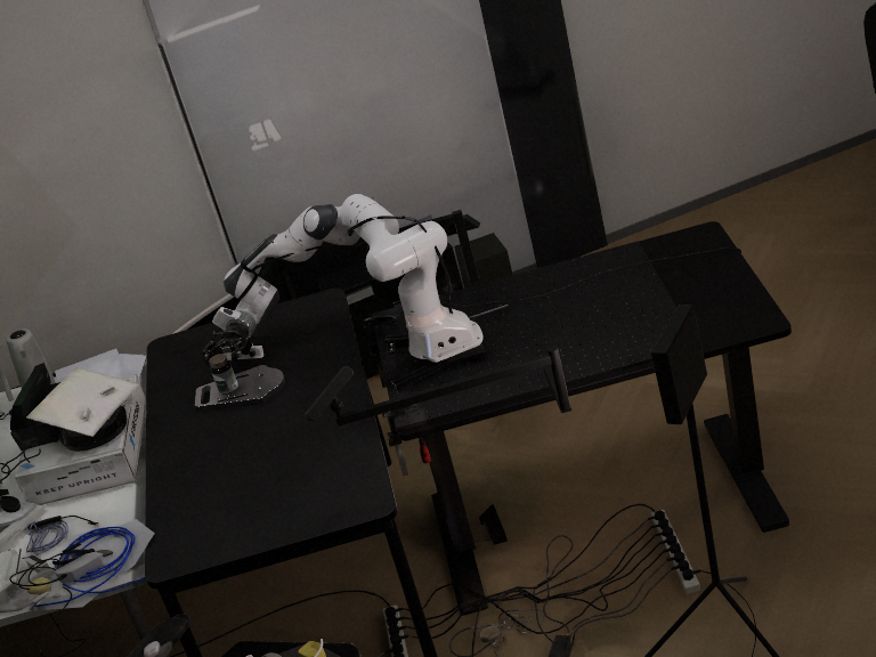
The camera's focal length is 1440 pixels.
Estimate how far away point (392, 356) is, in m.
4.38
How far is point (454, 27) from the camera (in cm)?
555.0
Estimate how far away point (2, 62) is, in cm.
502.2
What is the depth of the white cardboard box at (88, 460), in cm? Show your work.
Physical size ≈ 40.5 cm
Opposite edges: (24, 497), (142, 430)
Size in the image = √((142 - 24)² + (497 - 430)²) = 136 px
Distance = focal length × physical size / size in the image = 1440 × 40.5 / 136 = 428.8 cm
